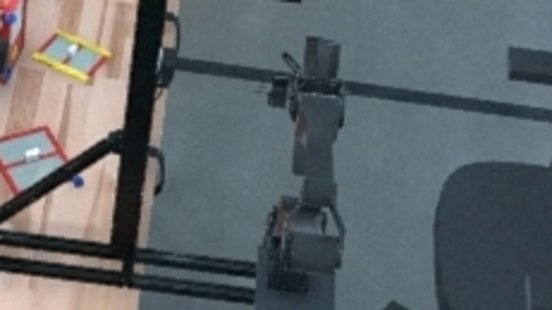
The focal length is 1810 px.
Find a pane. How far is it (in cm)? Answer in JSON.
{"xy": [70, 63], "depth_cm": 320.4}
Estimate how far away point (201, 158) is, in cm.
411.7
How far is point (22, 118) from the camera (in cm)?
308.9
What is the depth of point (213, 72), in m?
4.350
